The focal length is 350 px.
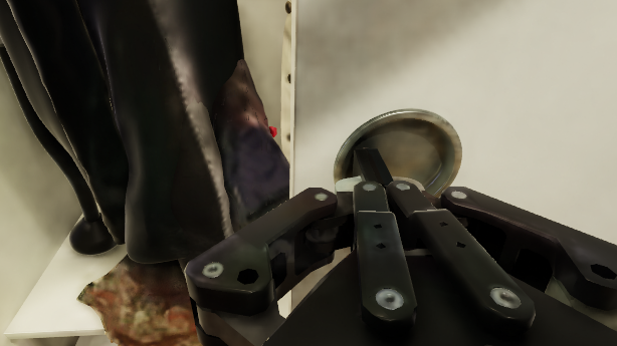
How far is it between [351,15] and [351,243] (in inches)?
3.29

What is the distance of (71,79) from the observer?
1.469 feet

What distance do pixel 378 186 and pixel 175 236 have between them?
1.469 ft

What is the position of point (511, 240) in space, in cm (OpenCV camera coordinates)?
(6.4, 2.1, 11.0)

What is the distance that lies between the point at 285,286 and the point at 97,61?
1.660 feet

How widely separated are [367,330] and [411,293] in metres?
0.013

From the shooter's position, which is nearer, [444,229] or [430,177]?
[444,229]

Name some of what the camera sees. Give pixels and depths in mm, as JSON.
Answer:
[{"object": "long dark coat", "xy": [56, 24], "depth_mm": 432}]

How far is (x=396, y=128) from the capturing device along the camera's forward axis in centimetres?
16.4

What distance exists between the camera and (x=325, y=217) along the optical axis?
0.120 metres

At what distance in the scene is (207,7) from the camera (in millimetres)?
516

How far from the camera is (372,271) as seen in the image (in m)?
0.082

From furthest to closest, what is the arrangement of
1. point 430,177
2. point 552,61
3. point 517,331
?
point 430,177, point 552,61, point 517,331

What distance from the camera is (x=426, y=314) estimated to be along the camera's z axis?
0.079 m

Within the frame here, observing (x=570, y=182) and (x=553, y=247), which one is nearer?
(x=553, y=247)

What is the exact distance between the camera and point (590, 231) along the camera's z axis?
0.681ft

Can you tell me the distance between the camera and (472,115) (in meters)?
0.156

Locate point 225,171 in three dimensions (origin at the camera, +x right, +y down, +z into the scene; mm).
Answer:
(-123, -1, 513)
